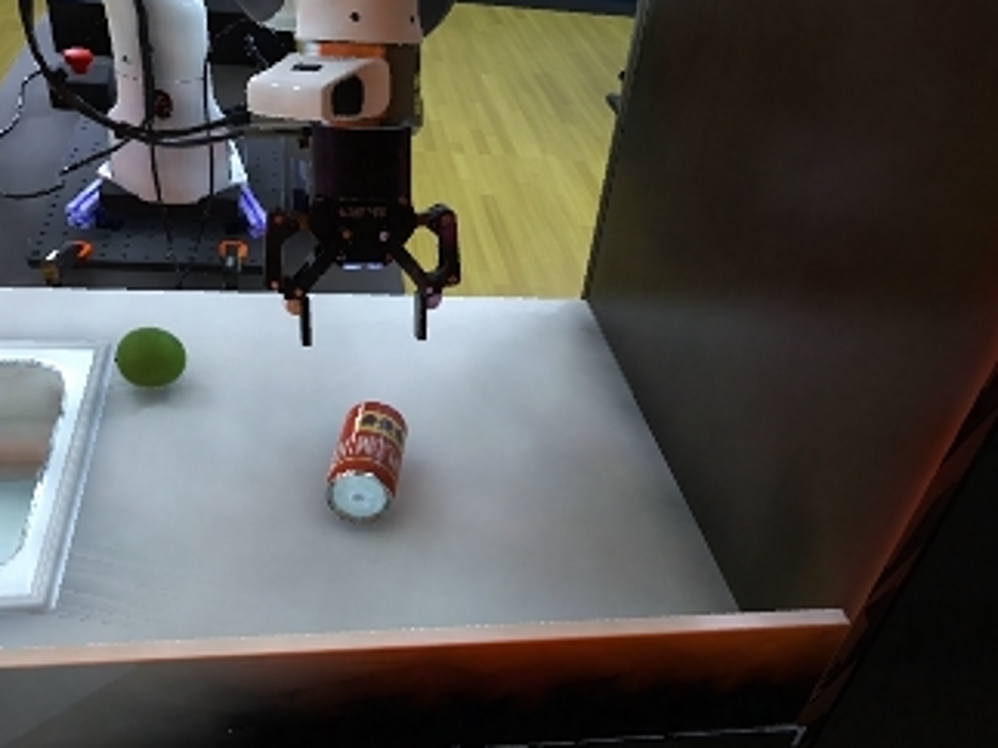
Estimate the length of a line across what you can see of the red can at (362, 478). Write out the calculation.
Actual size ≈ 10.9 cm
Edge pixels: (354, 522), (378, 402)
Apparent size = √((378 - 354)² + (522 - 402)²) = 122 px
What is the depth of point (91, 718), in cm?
54.0
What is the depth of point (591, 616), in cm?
72.0
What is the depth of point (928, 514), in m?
0.545
